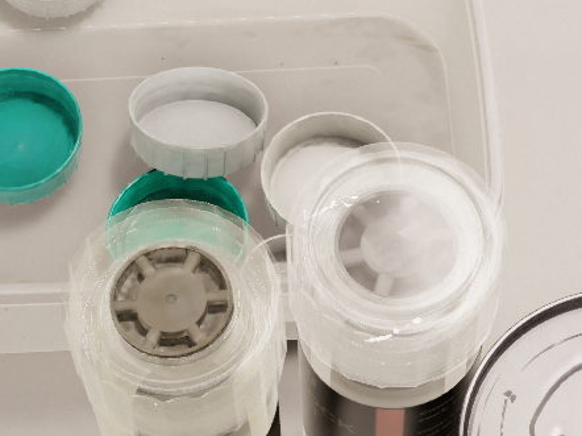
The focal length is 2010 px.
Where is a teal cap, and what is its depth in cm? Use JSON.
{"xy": [25, 121], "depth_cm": 59.3}
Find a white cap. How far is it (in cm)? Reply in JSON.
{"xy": [165, 123], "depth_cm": 58.4}
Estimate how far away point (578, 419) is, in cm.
43.6
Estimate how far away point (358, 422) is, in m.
0.465
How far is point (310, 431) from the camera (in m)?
0.499
